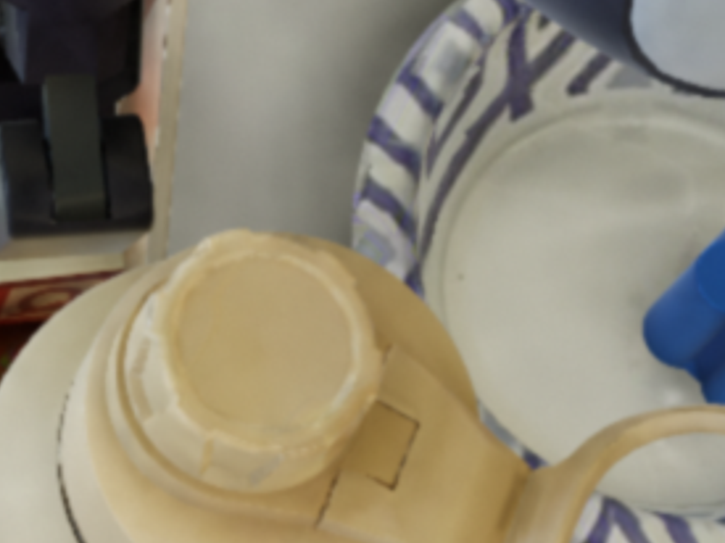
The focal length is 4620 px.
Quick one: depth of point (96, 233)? 84.8 cm from the camera.
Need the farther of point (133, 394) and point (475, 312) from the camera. The more distant is point (475, 312).
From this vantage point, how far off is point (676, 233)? 106.0 cm or so.
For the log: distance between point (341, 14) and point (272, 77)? Around 2.4 cm, point to point.
